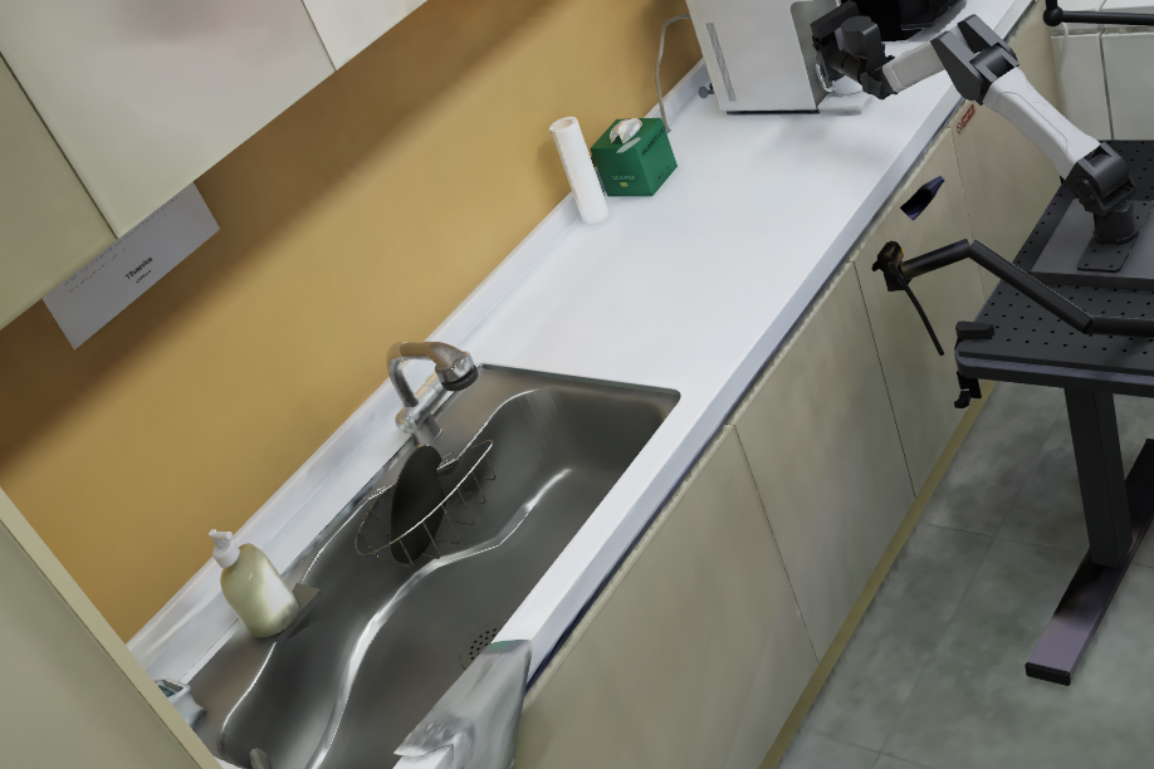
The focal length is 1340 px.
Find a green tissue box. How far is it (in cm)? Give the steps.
Pixel: (635, 143)
Edge pixels: (621, 119), (646, 195)
Size in the image = sqrt((646 - 621)^2 + (195 - 119)^2) = 80 px
True size: about 16.1 cm
Depth = focal length * true size / size in the image = 1340 * 16.1 / 80 = 269.7 cm
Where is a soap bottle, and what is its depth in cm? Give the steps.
Pixel: (249, 564)
Edge pixels: (223, 596), (271, 562)
Size in the image = sqrt((271 - 223)^2 + (596 - 562)^2) = 59 px
True size: about 8.7 cm
Depth = focal length * true size / size in the image = 1340 * 8.7 / 59 = 197.6 cm
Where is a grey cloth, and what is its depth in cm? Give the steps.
Pixel: (485, 762)
Edge pixels: (450, 688), (516, 745)
Size in the image = sqrt((516 - 450)^2 + (745 - 688)^2) = 87 px
True size: about 12.2 cm
Depth = focal length * true size / size in the image = 1340 * 12.2 / 87 = 187.9 cm
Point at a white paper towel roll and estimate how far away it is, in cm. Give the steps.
Pixel: (591, 210)
Edge pixels: (561, 118), (598, 223)
Size in the image = sqrt((598 - 561)^2 + (223 - 118)^2) = 111 px
True size: about 22.3 cm
Depth = focal length * true size / size in the image = 1340 * 22.3 / 111 = 269.2 cm
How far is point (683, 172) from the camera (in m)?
2.776
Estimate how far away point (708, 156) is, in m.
2.797
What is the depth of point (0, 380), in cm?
184.3
